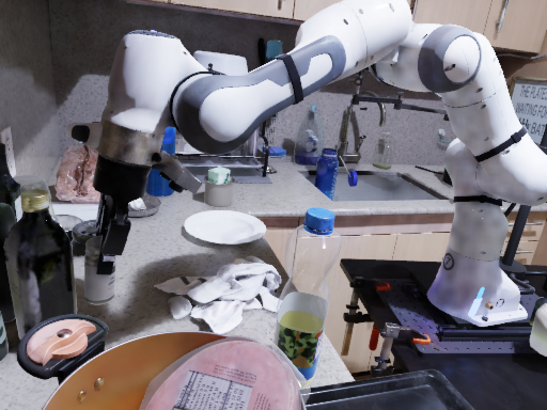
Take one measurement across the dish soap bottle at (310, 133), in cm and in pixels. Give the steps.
True size ≈ 27.0 cm
Edge pixels: (306, 165), (314, 104)
Size in pixels = √((314 - 306)² + (165 - 104)²) = 62 px
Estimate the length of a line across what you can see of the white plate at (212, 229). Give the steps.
True size ≈ 22.0 cm
Edge pixels: (185, 227), (266, 227)
Size in pixels = 266 - 185 = 81 px
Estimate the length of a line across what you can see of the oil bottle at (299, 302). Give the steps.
True size ≈ 7.3 cm
Edge pixels: (279, 298), (328, 308)
Size in pixels = √((328 - 279)² + (308 - 298)²) = 50 px
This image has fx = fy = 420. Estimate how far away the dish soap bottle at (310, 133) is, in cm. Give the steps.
Depth = focal length × true size / size in pixels = 420 × 27.0 / 62 = 182.9 cm
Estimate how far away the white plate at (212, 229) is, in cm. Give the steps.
Depth = focal length × true size / size in pixels = 420 × 22.0 / 81 = 114.1 cm
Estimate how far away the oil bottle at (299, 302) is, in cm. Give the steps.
Depth = focal length × true size / size in pixels = 420 × 7.3 / 50 = 61.3 cm
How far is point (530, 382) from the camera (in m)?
0.839
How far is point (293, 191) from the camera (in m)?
1.561
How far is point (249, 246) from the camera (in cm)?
109.6
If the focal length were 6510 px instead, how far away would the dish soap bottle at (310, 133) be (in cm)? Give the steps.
Depth = focal length × true size / size in pixels = 6510 × 27.0 / 62 = 2835.0 cm
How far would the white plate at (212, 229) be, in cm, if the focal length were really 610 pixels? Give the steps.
Depth = focal length × true size / size in pixels = 610 × 22.0 / 81 = 165.7 cm
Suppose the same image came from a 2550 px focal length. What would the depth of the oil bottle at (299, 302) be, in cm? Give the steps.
Depth = focal length × true size / size in pixels = 2550 × 7.3 / 50 = 372.3 cm
